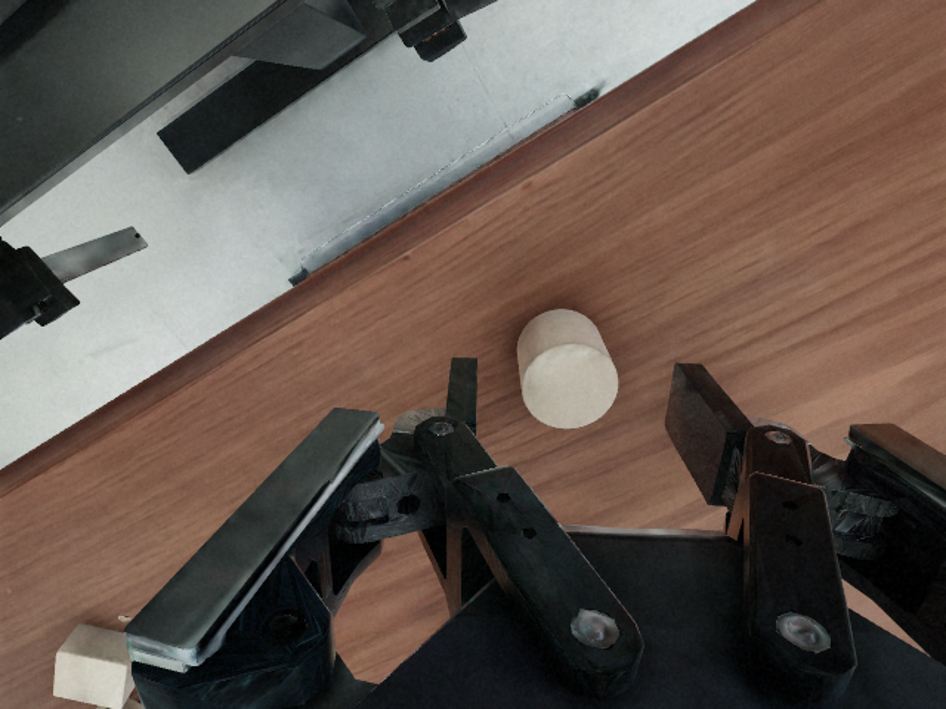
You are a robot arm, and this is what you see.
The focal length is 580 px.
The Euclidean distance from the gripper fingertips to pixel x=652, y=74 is 4 inches.
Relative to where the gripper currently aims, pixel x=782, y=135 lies 2 inches right and 3 inches up.
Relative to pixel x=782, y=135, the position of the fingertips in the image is lower.
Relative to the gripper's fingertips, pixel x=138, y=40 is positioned 6 inches left, 4 inches up and 3 inches forward.
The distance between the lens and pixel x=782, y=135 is 7 inches.
